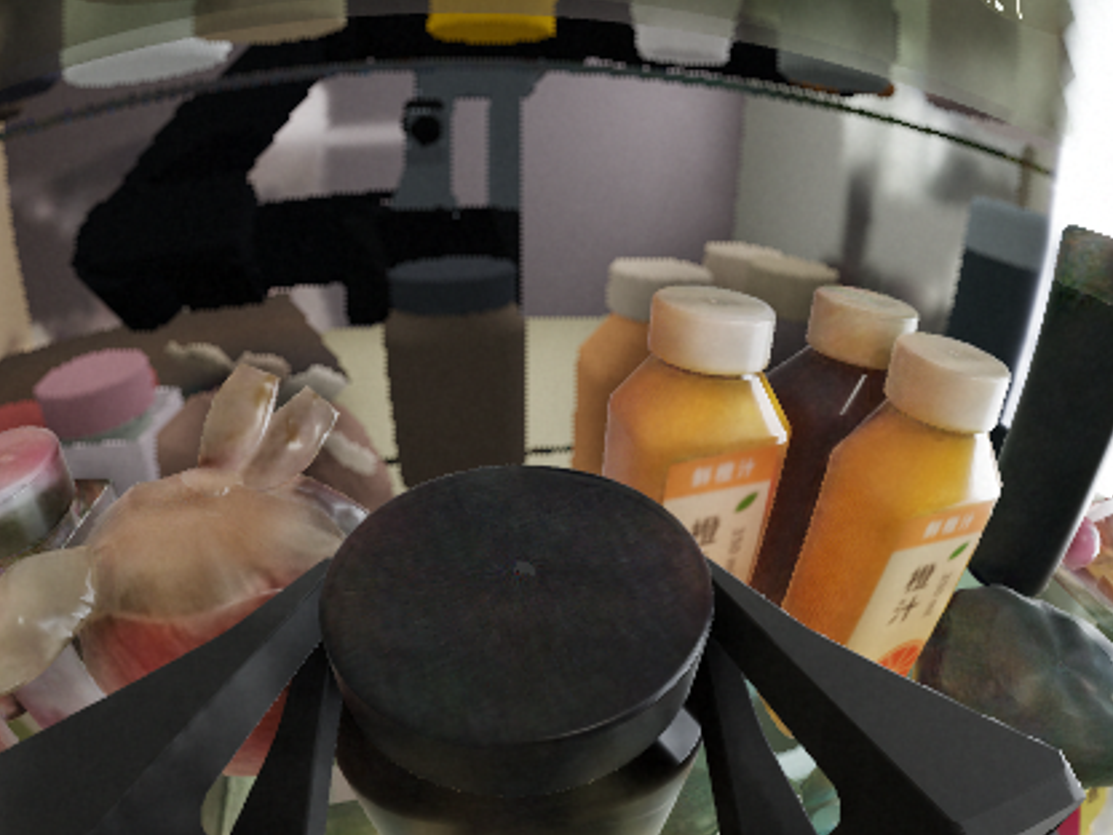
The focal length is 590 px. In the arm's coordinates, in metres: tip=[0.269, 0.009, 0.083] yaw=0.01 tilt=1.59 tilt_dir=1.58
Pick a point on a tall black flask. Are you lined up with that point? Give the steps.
Tall black flask: at (1068, 421)
Going straight down, the gripper lands at: (520, 821)
Gap right in the image ≈ 0.274 m
Gap up in the image ≈ 0.097 m
Image right, in the arm's axes = (cos(yaw), sin(yaw)) = (cos(0.01), sin(0.01)) = (1.000, 0.010)
Image up, in the arm's axes = (-sin(yaw), cos(yaw)) = (-0.010, 1.000)
Move = gap right × image right + gap up × image up = 0.274 × (1.000, 0.010) + 0.097 × (-0.010, 1.000) = (0.273, 0.100) m
New position = tip + move = (0.269, 0.009) + (0.273, 0.100) = (0.542, 0.109) m
Length of the move = √(0.273² + 0.100²) = 0.291 m
Lined up (within 0.02 m)? 0.291 ≥ 0.02, so no
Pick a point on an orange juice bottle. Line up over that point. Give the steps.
Orange juice bottle: at (884, 485)
Going straight down, the gripper lands at: (520, 821)
Gap right in the image ≈ 0.108 m
Gap up in the image ≈ 0.043 m
Image right, in the arm's axes = (cos(yaw), sin(yaw)) = (cos(0.01), sin(0.01)) = (1.000, 0.010)
Image up, in the arm's axes = (-sin(yaw), cos(yaw)) = (-0.010, 1.000)
Move = gap right × image right + gap up × image up = 0.108 × (1.000, 0.010) + 0.043 × (-0.010, 1.000) = (0.108, 0.044) m
New position = tip + move = (0.269, 0.009) + (0.108, 0.044) = (0.377, 0.053) m
Length of the move = √(0.108² + 0.044²) = 0.117 m
Lined up before the move (within 0.02 m)? 0.117 ≥ 0.02, so no
